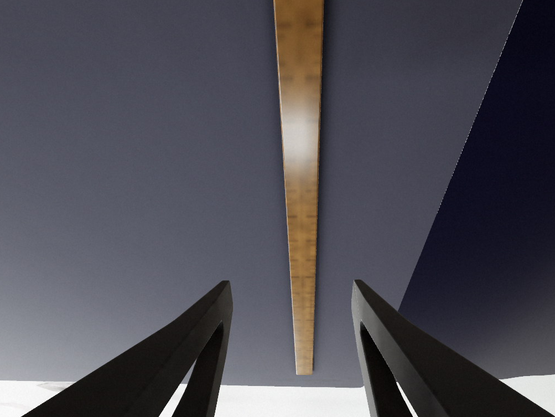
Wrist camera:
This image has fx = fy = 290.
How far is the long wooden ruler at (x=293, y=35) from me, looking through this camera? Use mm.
About 136 mm.
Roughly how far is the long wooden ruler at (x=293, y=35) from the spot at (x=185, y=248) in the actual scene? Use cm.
About 19.1 cm.
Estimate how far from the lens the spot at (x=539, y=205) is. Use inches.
About 8.1 in.
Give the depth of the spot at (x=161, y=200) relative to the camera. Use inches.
About 8.7 in.
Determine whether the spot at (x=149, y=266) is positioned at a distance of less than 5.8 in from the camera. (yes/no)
No.
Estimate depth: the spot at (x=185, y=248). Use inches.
About 10.1 in.
